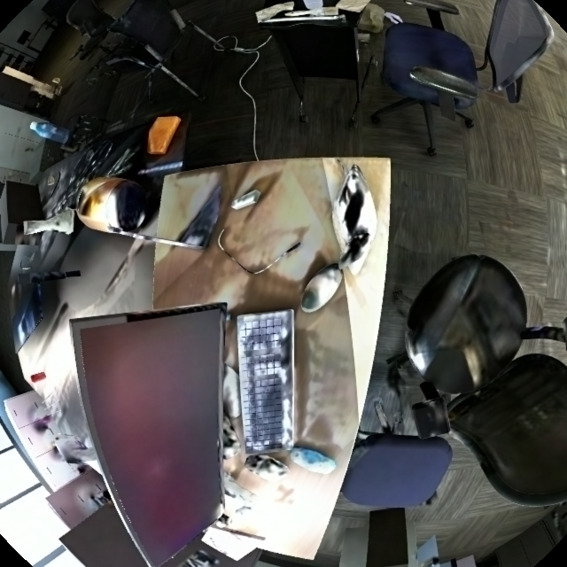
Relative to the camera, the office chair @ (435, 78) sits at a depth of 60.4 cm.
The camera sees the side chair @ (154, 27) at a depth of 90.7 cm.
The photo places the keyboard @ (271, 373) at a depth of 66.6 cm.
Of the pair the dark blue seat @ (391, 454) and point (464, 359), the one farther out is the dark blue seat @ (391, 454).
